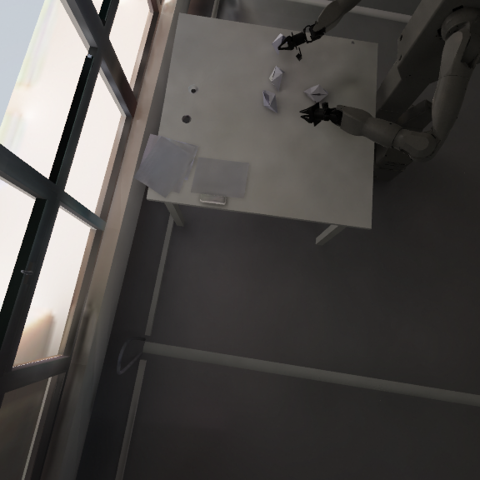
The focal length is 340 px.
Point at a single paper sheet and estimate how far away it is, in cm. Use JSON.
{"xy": [234, 183], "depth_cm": 187.1}
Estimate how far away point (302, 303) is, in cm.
247.0
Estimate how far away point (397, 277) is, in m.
2.552
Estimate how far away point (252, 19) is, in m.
2.979
